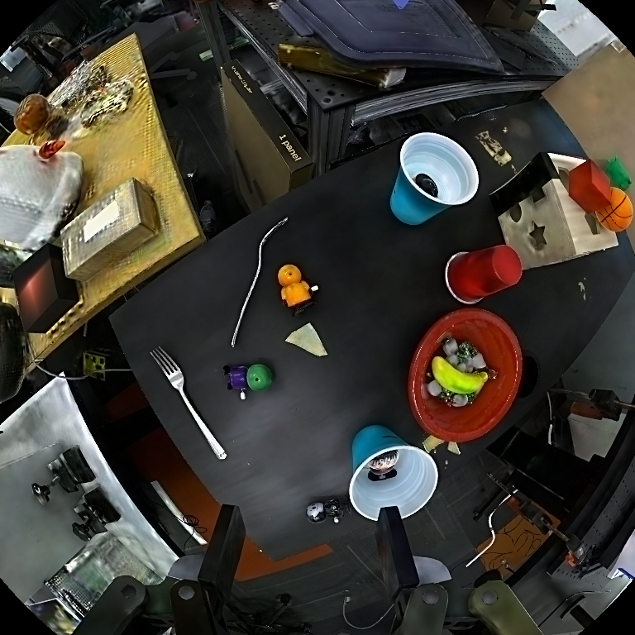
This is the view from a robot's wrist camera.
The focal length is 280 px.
fingertips to the red cup at (484, 279), forward component along the gripper's pointing direction only? Answer in millimeters. Answer: 225 mm
fingertips to the small silver box at (81, 241), forward component along the gripper's pointing direction only? Answer in millimeters. Answer: 238 mm
fingertips to the orange toy at (292, 288), forward component along the gripper's pointing direction only? Answer in millimeters. Answer: 268 mm
fingertips to the fork at (178, 377), forward component along the gripper's pointing direction only? Answer in millimeters. Answer: 256 mm
